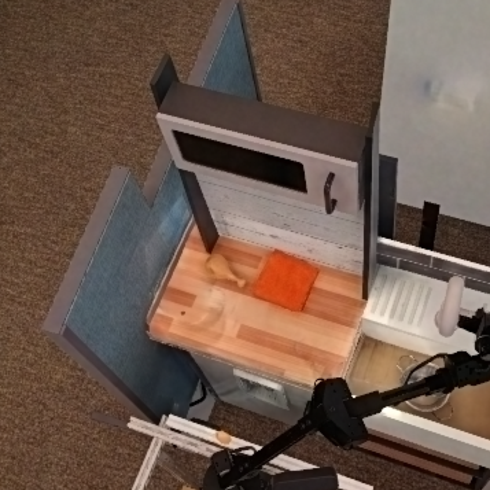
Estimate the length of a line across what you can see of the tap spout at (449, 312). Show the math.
Physical span ≈ 10.5 cm
Edge pixels: (444, 337), (458, 276)
Span in the image = √((458 - 444)² + (337 - 276)²) = 63 px
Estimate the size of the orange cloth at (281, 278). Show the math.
Physical span ≈ 10.6 cm
Edge pixels: (262, 270), (310, 291)
Span in the image = √((310 - 262)² + (291 - 270)²) = 52 px
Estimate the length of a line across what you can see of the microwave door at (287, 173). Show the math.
Physical span ≈ 31.9 cm
Edge pixels: (166, 142), (357, 192)
Span in the image = √((357 - 166)² + (192 - 142)²) = 197 px
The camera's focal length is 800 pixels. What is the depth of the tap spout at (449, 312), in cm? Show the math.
Depth = focal length · physical span / span in the image = 800 · 10.5 / 63 = 133.3 cm
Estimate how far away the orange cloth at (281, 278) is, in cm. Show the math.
Depth = focal length · physical span / span in the image = 800 · 10.6 / 52 = 163.1 cm
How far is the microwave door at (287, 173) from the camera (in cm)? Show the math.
Depth = focal length · physical span / span in the image = 800 · 31.9 / 197 = 129.5 cm
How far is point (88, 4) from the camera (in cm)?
269.9
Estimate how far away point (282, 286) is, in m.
1.597
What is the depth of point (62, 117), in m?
2.515
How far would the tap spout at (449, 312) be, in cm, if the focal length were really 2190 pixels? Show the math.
Depth = focal length · physical span / span in the image = 2190 · 10.5 / 63 = 365.0 cm
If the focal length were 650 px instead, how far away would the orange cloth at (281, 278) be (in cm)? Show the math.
Depth = focal length · physical span / span in the image = 650 · 10.6 / 52 = 132.5 cm
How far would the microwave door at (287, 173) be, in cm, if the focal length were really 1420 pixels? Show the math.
Depth = focal length · physical span / span in the image = 1420 · 31.9 / 197 = 229.9 cm
